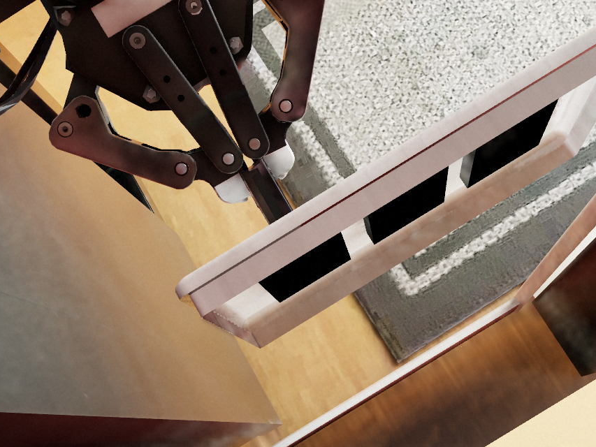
The switch plate at pixel [275, 263] is at a depth of 29.1 centimetres.
The camera is separated from pixel [403, 202] by 34.0 centimetres.
The real-world distance between pixel [217, 95] and the switch plate at pixel [275, 263] is approximately 9.2 centimetres.
Of pixel [86, 311] and pixel [584, 5], the one nearer the lens is pixel [86, 311].
Pixel [52, 436] lies at roughly 56.3 centimetres from the camera.
From where the picture was taken, pixel [420, 149] is about 29.0 centimetres away.
The segment joining pixel [584, 5] and pixel [179, 207] has a length of 78.5 centimetres.
Pixel [179, 207] appears at a camera distance of 159.4 centimetres.
